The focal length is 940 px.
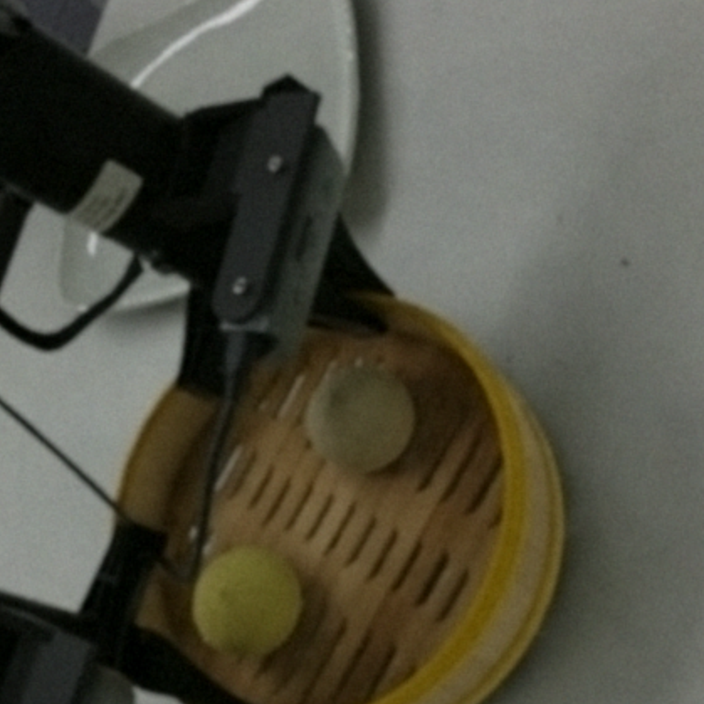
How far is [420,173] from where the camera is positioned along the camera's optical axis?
584 mm

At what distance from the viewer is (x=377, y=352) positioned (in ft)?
1.621

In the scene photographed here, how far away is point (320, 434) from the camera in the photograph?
450 millimetres

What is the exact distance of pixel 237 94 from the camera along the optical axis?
0.676 m

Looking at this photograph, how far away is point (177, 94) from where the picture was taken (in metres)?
0.707

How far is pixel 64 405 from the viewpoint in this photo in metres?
0.649

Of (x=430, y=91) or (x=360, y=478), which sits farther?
(x=430, y=91)

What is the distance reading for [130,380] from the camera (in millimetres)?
629

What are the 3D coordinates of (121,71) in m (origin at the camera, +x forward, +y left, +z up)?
(0.739, 0.172, 0.200)

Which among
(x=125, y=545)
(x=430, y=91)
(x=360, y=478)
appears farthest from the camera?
(x=430, y=91)

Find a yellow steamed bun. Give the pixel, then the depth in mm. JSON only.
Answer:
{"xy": [242, 602], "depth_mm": 426}

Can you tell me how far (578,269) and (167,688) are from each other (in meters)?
0.295

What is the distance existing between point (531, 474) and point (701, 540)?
84mm

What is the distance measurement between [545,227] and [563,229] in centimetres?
1.0

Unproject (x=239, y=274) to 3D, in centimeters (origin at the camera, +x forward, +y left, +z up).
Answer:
(33.7, 4.0, 2.5)

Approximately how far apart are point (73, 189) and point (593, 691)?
305mm

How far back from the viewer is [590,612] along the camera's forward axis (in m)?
0.431

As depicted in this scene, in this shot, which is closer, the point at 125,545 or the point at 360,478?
the point at 125,545
